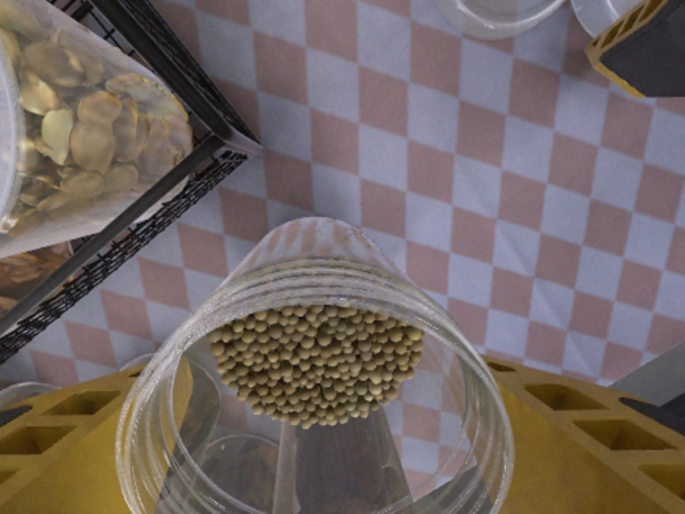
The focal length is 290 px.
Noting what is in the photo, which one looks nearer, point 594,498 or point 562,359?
point 594,498

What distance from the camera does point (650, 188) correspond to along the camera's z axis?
0.214m

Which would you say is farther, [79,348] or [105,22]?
[79,348]

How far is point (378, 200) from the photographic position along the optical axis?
19.3cm

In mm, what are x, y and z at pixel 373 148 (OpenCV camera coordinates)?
(18, -70, 183)

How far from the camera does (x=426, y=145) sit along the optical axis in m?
0.187

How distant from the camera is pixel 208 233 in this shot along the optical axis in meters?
0.184

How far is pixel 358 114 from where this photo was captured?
0.577 feet

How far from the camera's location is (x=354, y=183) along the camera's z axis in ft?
0.615

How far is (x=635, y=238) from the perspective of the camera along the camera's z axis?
223 mm

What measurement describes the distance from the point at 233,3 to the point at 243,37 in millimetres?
18

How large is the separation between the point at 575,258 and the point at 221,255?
249 millimetres

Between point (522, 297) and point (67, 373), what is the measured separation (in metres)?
0.343

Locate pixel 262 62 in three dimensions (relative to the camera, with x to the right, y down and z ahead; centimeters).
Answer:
(-4.9, -11.6, 16.1)

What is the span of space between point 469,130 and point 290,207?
0.124 meters

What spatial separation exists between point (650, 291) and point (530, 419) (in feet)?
0.825

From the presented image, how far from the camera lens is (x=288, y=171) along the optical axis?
0.590ft

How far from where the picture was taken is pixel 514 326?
0.762 feet

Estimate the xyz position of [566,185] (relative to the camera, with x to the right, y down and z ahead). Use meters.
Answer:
(0.146, -0.049, 0.206)

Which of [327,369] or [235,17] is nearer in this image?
[327,369]

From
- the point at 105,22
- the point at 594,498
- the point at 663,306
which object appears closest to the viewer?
the point at 594,498

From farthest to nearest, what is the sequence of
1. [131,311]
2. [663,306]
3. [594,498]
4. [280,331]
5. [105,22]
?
[663,306]
[131,311]
[105,22]
[280,331]
[594,498]

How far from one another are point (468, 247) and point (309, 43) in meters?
0.166
